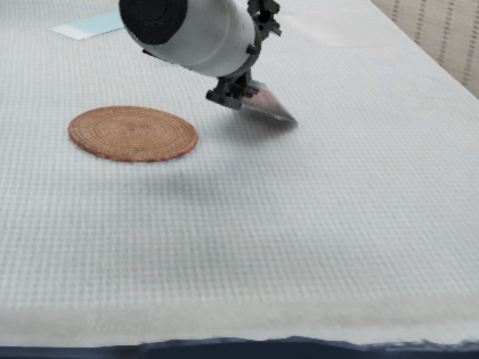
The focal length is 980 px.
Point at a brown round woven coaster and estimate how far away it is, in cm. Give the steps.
Pixel: (145, 145)
Endpoints: (68, 134), (198, 134)
Size in pixels = 198 - 68 = 130 px
Actual size ≈ 15.9 cm
Depth = focal length · actual size / size in pixels = 980 · 15.9 / 130 = 119.9 cm
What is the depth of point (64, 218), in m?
1.003
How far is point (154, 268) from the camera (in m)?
0.934
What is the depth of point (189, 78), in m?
1.426
